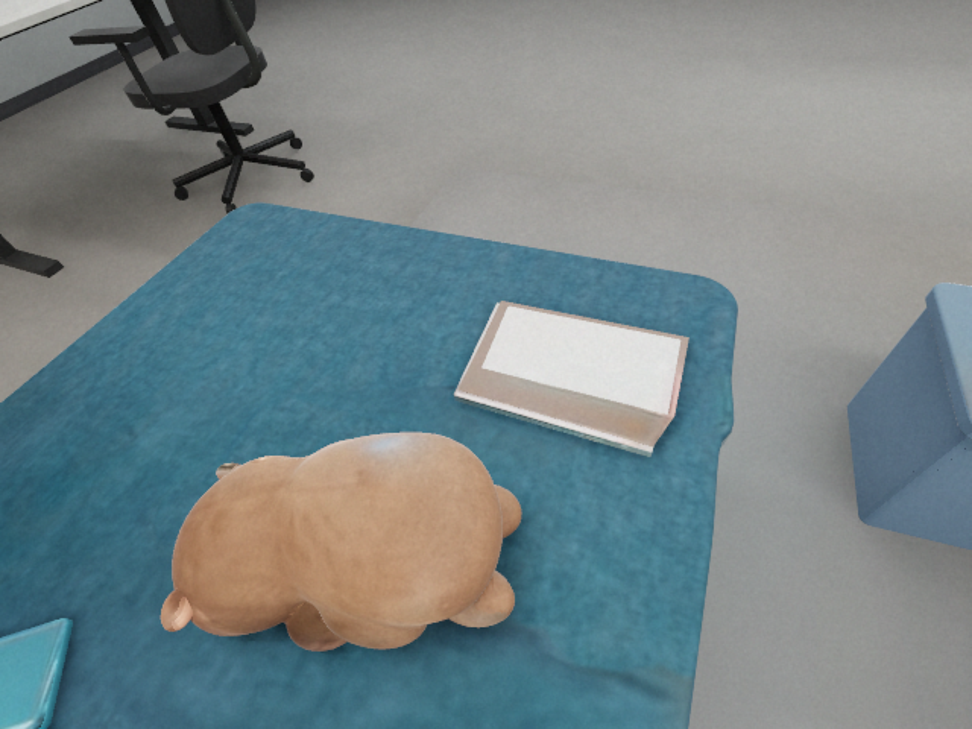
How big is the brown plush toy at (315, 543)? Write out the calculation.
Physical span ≈ 21.0 cm
Edge pixels: (173, 549), (508, 535)
Span in the image = √((508 − 173)² + (549 − 535)²) = 335 px
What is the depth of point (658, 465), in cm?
40.2
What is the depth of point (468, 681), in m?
0.320
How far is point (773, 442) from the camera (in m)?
1.179
